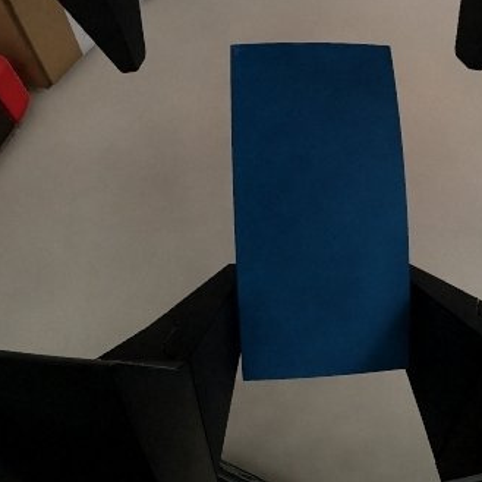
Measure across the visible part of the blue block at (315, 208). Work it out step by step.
Real span ~ 4.0 cm
Edges: (234, 212), (407, 205)
Apparent span = sqrt((407 - 234)**2 + (212 - 205)**2) = 173 px
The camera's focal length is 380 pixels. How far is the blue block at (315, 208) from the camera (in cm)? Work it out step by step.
Depth = focal length * real span / apparent span = 380 * 4.0 / 173 = 8.8 cm
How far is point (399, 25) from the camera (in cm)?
33.9
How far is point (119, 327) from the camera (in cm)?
21.4
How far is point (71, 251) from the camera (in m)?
0.233
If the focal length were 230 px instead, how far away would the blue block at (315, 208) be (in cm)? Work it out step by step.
Depth = focal length * real span / apparent span = 230 * 4.0 / 173 = 5.3 cm
